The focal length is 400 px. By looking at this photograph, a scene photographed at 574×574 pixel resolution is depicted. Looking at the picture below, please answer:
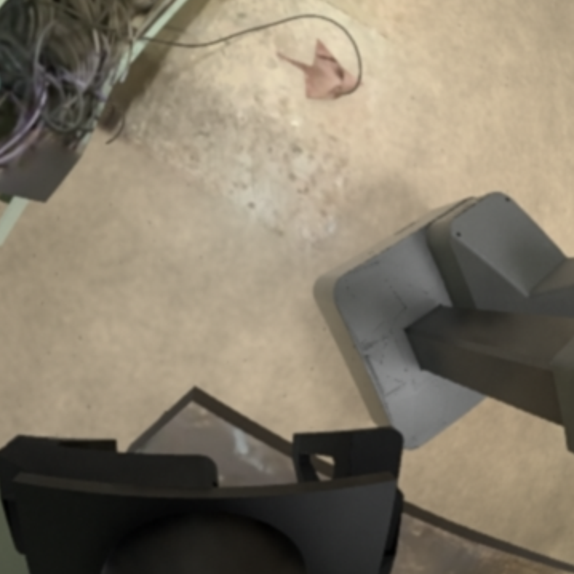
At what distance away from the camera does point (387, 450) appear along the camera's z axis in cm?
13.1

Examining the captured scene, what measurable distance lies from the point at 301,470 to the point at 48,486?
12.3cm

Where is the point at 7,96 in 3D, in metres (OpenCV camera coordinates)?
(-0.545, -0.379, 0.598)

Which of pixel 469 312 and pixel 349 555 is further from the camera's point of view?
pixel 469 312

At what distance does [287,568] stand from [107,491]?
1.87 inches

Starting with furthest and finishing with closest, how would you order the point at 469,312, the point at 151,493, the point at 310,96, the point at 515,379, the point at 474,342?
the point at 310,96, the point at 469,312, the point at 474,342, the point at 515,379, the point at 151,493

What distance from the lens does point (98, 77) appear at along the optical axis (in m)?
0.73

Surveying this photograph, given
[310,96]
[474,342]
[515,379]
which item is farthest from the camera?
[310,96]

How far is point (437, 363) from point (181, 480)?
0.84 metres

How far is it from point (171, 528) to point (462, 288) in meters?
0.92

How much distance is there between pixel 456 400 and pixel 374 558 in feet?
3.29

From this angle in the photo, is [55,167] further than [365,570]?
Yes

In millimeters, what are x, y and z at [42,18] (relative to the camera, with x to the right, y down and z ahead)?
(-502, -581, 612)

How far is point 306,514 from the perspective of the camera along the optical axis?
95 mm

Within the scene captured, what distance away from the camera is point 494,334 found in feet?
2.15

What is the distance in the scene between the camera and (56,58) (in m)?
0.64

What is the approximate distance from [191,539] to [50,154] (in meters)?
0.83

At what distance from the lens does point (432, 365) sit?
34.50 inches

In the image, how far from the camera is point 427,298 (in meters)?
0.96

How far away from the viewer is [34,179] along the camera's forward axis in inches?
26.99

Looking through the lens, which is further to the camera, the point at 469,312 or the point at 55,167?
the point at 469,312

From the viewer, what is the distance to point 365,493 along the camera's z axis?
0.10 meters

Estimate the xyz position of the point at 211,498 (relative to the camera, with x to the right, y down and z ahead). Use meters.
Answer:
(-0.016, 0.053, 0.090)
